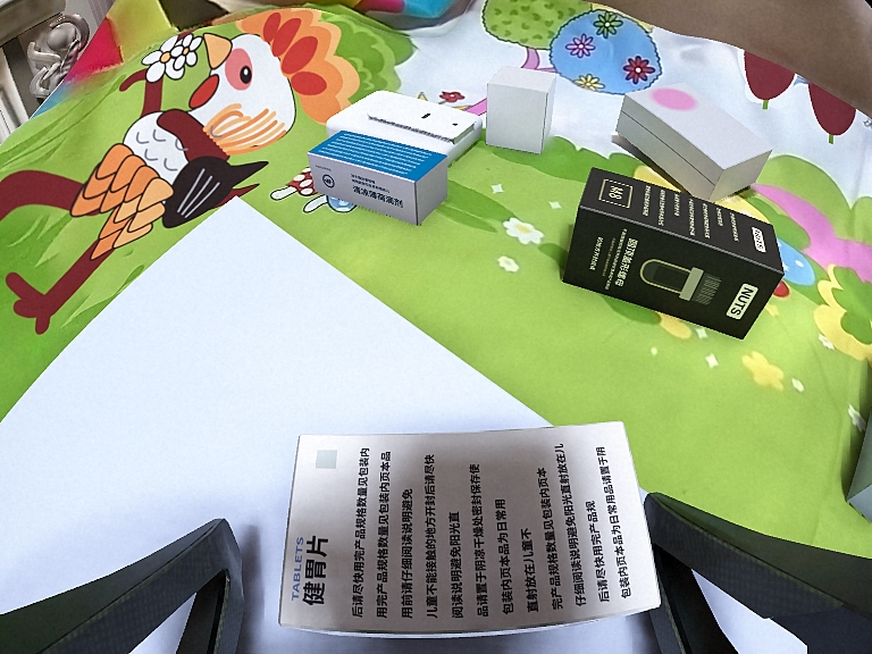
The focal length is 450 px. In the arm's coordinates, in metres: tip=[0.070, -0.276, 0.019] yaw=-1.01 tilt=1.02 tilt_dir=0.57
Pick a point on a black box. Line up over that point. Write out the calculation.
Black box: at (719, 276)
Going straight down, the gripper lands at: (438, 559)
Gap right in the image ≈ 0.111 m
Gap up in the image ≈ 0.079 m
Image right, in the arm's axes = (cos(yaw), sin(yaw)) = (cos(-1.01), sin(-1.01)) = (0.532, -0.847)
Image up, in the arm's axes = (-sin(yaw), cos(yaw)) = (0.847, 0.532)
Move = gap right × image right + gap up × image up = 0.111 × (0.532, -0.847) + 0.079 × (0.847, 0.532) = (0.126, -0.052) m
Goal = tip + move = (0.070, -0.276) + (0.126, -0.052) = (0.196, -0.328) m
Length of the move = √(0.126² + (-0.052)²) = 0.136 m
Lined up already (within 0.02 m)? 0.136 ≥ 0.02, so no
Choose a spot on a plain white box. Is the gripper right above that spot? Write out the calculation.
Plain white box: at (517, 124)
Going straight down, the gripper lands at: (438, 559)
Gap right in the image ≈ 0.061 m
Gap up in the image ≈ 0.224 m
Image right, in the arm's axes = (cos(yaw), sin(yaw)) = (cos(-1.01), sin(-1.01)) = (0.532, -0.847)
Image up, in the arm's axes = (-sin(yaw), cos(yaw)) = (0.847, 0.532)
Move = gap right × image right + gap up × image up = 0.061 × (0.532, -0.847) + 0.224 × (0.847, 0.532) = (0.222, 0.068) m
Goal = tip + move = (0.070, -0.276) + (0.222, 0.068) = (0.292, -0.208) m
Length of the move = √(0.222² + 0.068²) = 0.232 m
Lined up (within 0.02 m)? 0.232 ≥ 0.02, so no
